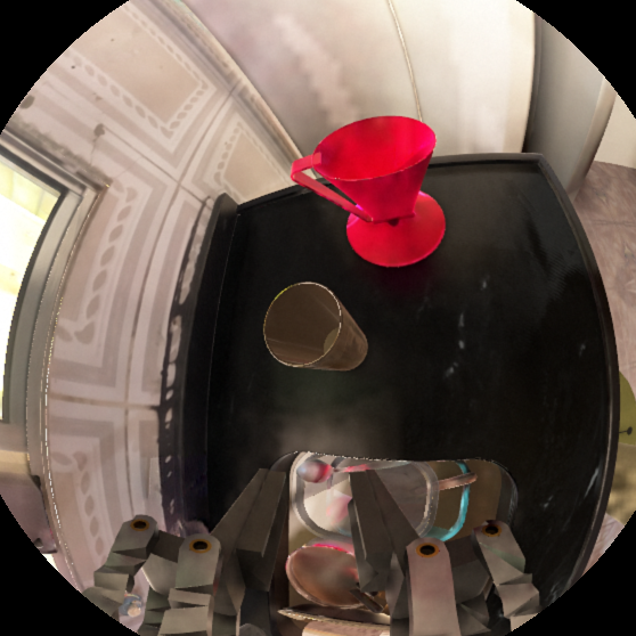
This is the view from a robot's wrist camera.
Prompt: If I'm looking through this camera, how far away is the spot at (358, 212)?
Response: approx. 28.2 cm

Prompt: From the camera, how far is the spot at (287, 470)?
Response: approx. 32.1 cm

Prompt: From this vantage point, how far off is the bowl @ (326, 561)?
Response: approx. 23.3 cm

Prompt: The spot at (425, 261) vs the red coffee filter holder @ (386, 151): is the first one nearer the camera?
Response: no

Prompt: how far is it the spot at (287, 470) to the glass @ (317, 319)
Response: approx. 23.2 cm

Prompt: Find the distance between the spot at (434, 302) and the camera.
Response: approx. 25.5 cm

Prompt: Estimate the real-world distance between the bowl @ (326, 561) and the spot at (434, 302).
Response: approx. 36.7 cm

